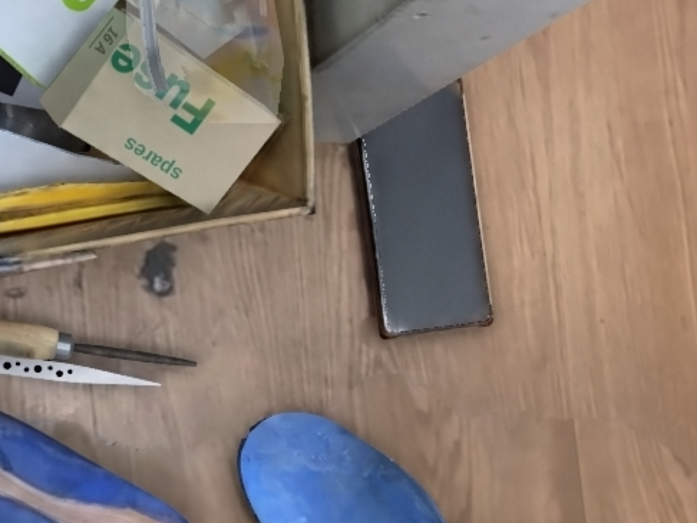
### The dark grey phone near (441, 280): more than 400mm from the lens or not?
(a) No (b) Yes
b

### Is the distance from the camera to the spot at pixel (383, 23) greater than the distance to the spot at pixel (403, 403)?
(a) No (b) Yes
a

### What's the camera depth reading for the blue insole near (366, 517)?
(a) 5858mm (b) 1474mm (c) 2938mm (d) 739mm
d

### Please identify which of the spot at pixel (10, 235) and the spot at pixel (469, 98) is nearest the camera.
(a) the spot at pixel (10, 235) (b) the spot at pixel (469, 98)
a

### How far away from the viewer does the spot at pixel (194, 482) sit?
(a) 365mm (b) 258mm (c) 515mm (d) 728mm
d

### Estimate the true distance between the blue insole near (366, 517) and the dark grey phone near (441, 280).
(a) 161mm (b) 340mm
a

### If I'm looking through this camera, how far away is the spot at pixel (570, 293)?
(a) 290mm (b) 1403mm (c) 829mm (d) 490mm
c

